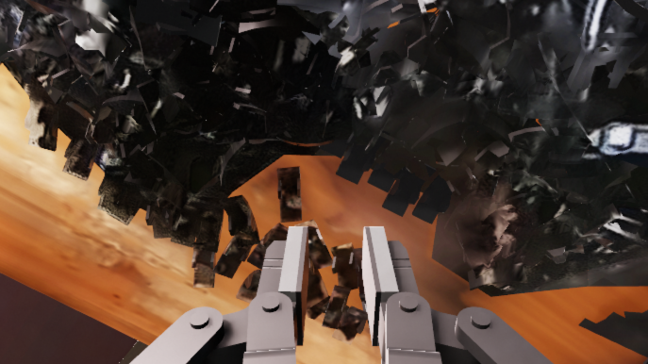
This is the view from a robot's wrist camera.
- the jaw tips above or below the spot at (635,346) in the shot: above
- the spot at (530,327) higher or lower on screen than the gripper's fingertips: lower
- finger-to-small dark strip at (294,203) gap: 78 mm
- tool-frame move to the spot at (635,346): right by 187 mm / down by 123 mm / forward by 74 mm
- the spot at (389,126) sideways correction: right by 25 mm
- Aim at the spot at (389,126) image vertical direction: up
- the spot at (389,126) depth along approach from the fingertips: 71 mm
